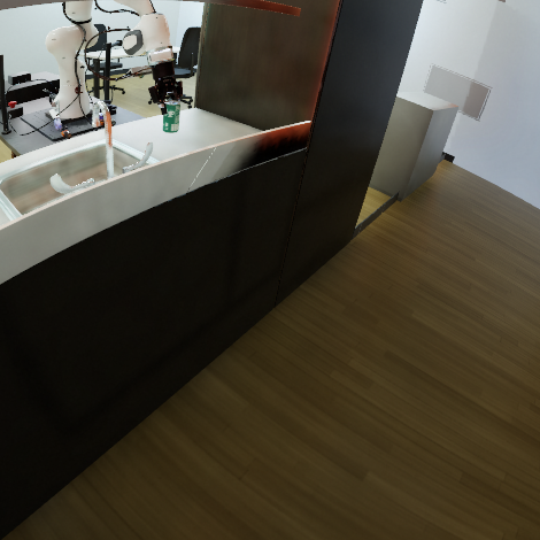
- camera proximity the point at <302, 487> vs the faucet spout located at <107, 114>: The faucet spout located at <107, 114>
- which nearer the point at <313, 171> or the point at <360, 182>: The point at <313, 171>
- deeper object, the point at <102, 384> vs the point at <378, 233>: The point at <378, 233>
